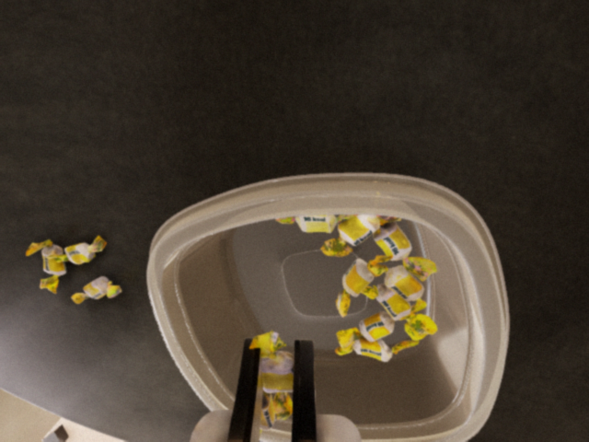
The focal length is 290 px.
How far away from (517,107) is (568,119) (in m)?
0.023

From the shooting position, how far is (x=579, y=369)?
19.3cm

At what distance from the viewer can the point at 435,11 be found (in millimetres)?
130

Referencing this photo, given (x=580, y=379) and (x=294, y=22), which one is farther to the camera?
(x=580, y=379)

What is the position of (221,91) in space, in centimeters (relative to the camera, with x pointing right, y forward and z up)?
(-4.0, 16.2, 7.1)

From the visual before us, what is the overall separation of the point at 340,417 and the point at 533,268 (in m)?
0.152

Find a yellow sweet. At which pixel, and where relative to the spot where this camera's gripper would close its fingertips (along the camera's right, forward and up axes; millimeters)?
(283, 362), offset (2, -6, -2)

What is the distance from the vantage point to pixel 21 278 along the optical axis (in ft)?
0.860

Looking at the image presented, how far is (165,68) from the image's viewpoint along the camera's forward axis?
6.38 inches

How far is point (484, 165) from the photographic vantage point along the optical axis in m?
0.152

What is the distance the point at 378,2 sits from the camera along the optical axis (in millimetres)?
132

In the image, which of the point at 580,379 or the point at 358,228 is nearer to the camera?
the point at 358,228

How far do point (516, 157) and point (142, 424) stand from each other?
1.397 ft

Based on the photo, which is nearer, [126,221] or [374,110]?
[374,110]

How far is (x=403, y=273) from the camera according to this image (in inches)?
6.79

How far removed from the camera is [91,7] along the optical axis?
156 millimetres

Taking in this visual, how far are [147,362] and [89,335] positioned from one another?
61 millimetres

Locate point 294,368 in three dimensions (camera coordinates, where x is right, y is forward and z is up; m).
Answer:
(0.000, 0.101, -0.051)
